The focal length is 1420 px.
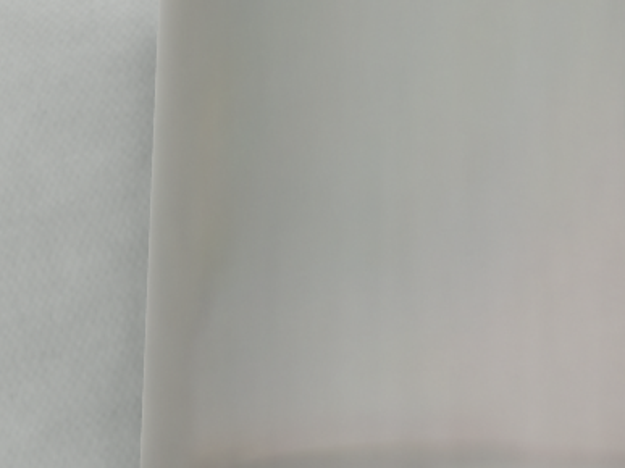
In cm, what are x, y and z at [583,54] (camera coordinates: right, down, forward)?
(3.3, -2.2, 17.1)

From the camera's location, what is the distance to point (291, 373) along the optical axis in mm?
159

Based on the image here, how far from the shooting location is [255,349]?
164mm

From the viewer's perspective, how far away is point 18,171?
26.2cm

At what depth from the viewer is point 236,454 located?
16.0 centimetres

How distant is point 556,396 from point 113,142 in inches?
5.01

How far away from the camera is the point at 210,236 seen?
0.18 meters

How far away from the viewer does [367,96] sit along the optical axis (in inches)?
6.68

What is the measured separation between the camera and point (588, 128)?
6.59 inches

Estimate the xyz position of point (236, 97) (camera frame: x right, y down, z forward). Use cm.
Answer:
(-0.9, -1.7, 18.1)

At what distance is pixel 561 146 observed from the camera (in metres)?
0.17

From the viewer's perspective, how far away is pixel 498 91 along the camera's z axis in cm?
16.7

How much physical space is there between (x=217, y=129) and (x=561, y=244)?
48 millimetres

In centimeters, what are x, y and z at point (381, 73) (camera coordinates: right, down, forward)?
(0.8, -1.9, 17.0)
